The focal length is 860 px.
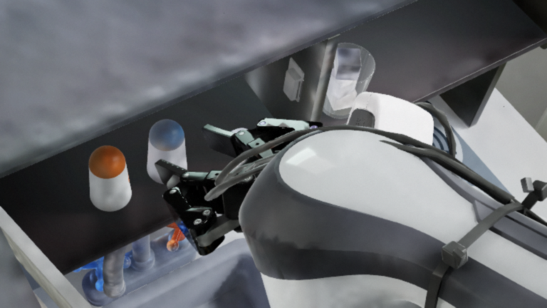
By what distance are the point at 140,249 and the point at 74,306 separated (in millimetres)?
350

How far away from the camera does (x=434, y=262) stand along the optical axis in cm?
34.5

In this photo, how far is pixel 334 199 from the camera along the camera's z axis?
1.230 ft

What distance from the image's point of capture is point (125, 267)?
854 millimetres

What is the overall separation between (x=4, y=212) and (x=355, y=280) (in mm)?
265

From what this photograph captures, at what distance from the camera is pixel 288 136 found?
1.436 ft

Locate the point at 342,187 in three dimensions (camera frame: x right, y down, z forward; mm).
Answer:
(30, 15, 378)

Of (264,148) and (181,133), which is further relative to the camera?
(181,133)

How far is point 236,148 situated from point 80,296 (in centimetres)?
21.2

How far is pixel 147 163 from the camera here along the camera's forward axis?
28.86 inches

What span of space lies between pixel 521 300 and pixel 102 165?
0.420 m

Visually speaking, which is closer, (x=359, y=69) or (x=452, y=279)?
(x=452, y=279)

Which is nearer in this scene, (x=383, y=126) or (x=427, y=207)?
(x=427, y=207)

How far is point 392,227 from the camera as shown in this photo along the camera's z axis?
0.359 m

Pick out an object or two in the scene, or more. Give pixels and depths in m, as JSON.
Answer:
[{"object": "white bottle", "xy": [113, 185], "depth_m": 0.689}]

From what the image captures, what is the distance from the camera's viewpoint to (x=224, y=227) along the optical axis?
60.6cm

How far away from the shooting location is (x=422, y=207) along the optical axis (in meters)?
0.366

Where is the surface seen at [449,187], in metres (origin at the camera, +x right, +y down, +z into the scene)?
(0.078, 0.015, 0.380)
